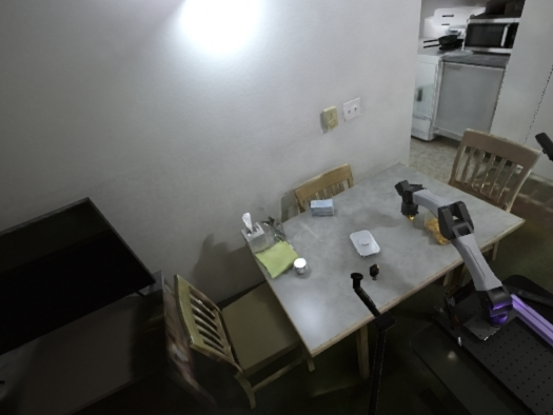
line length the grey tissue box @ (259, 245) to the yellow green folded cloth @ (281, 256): 0.15 metres
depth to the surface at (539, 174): 2.56 metres
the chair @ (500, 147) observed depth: 1.68 metres
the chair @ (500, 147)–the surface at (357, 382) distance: 1.63 metres
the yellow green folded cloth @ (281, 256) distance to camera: 1.50 metres
